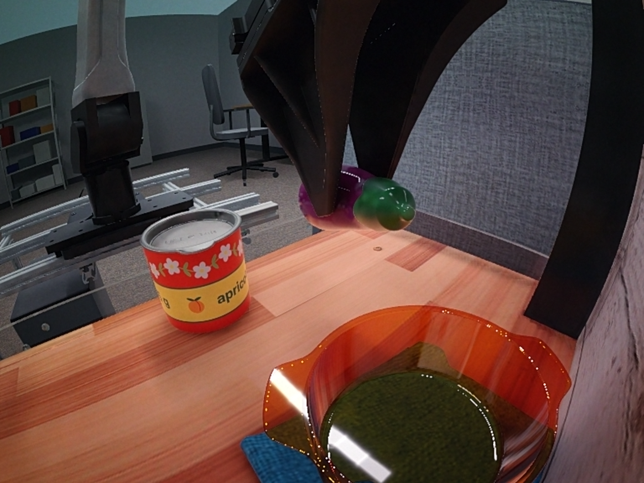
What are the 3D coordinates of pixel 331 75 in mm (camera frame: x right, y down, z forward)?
(3, -54, 87)

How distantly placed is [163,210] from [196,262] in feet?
0.720

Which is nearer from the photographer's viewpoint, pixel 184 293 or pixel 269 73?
pixel 269 73

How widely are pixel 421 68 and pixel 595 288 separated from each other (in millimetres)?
158

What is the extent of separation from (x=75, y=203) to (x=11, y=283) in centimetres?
35.3

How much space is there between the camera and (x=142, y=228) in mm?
304

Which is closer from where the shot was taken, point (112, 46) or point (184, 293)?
point (184, 293)

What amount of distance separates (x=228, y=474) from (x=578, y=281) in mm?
208

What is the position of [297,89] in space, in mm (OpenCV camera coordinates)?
(-10, -63, 112)

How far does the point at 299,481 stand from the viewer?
81 mm

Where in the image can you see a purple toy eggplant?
[352, 209]

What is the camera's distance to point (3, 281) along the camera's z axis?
20.0 centimetres

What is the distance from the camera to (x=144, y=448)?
3.68 inches

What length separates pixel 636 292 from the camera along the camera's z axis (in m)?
0.063

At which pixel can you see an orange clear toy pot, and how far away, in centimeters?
[459,429], 9.5 centimeters

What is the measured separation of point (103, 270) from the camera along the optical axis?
1.243m

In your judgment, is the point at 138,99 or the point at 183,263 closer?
the point at 183,263

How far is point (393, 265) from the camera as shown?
0.237 meters

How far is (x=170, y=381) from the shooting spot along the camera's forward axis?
0.131 m
